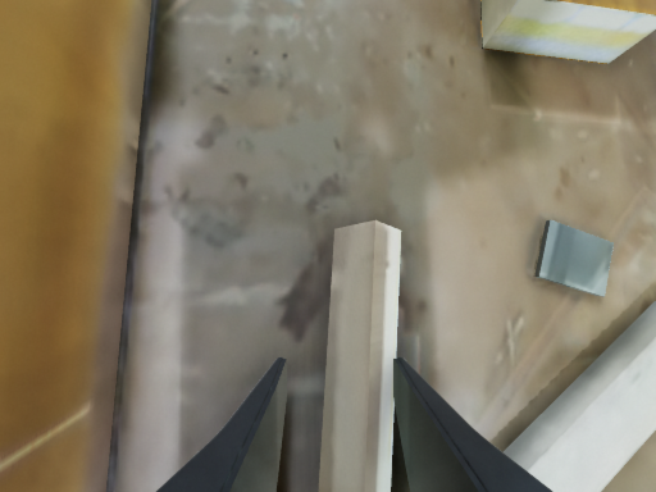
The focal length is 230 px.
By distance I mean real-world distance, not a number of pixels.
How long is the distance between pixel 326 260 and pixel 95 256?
65 mm

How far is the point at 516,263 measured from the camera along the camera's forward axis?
0.292 ft

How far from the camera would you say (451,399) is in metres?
0.08

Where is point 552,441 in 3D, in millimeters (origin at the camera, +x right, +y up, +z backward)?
(71, -62, -74)

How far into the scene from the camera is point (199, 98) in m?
0.09

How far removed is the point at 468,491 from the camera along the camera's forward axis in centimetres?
3.4

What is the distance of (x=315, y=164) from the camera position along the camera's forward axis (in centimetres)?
8.7

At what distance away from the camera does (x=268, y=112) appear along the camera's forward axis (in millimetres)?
87

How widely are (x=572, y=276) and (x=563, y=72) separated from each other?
8.9 centimetres

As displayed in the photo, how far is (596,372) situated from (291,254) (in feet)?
0.38

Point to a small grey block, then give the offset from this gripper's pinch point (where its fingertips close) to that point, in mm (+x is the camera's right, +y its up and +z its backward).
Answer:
(559, 245), offset (85, 39, -19)

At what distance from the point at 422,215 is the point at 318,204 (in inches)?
1.55

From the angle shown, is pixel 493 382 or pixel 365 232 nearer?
pixel 365 232

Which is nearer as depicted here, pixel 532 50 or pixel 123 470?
pixel 123 470

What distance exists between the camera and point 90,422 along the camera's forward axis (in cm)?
6.2

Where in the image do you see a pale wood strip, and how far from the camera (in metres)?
[350, 365], 0.062 metres

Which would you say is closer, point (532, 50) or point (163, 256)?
point (163, 256)

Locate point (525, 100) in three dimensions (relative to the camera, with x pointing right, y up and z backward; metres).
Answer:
(0.083, 0.061, -0.098)

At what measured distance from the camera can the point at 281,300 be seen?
0.262ft
